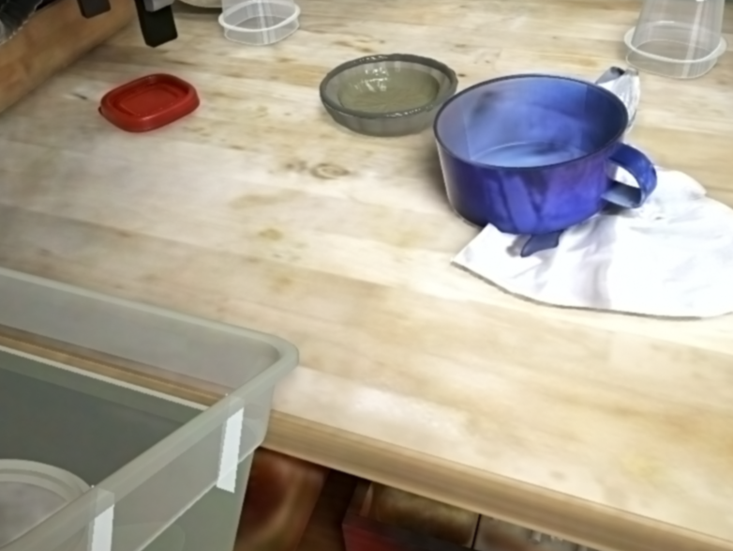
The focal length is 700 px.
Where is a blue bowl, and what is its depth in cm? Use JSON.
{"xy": [528, 136], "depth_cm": 46.4}
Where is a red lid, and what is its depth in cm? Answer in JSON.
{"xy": [132, 100], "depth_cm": 55.3}
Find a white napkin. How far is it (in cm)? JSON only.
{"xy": [695, 242], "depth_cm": 37.5}
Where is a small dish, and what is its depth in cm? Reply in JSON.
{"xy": [389, 108], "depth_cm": 51.2}
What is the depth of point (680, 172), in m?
0.420
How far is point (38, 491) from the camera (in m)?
0.351
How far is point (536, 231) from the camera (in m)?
0.393
